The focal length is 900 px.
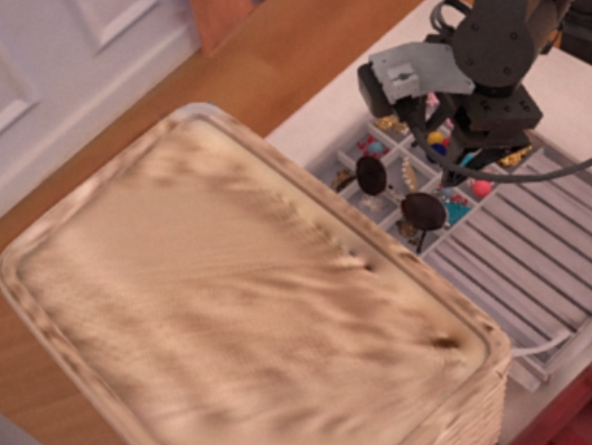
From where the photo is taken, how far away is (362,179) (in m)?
0.916

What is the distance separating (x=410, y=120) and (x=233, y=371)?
234mm

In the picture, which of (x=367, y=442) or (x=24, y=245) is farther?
(x=24, y=245)

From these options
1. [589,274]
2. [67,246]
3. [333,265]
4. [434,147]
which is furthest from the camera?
[434,147]

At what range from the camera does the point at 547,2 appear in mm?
623

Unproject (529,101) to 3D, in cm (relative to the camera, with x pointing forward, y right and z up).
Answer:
(72.7, 18.7, 9.7)

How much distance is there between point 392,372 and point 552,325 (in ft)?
0.937

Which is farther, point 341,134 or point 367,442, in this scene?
point 341,134

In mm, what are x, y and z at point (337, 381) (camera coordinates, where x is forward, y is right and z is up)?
(597, 27, -105)

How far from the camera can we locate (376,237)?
0.639m

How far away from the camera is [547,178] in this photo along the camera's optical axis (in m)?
0.636

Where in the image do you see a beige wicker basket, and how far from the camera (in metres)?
(383,371), 0.596 metres

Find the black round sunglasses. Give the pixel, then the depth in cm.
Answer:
(376, 181), 91.2 cm

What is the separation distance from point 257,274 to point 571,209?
378 mm

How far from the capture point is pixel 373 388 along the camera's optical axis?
591 millimetres

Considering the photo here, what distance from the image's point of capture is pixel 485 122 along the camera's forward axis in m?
0.697

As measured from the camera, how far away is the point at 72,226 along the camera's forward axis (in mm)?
693

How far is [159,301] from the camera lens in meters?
0.648

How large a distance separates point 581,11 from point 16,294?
67.4cm
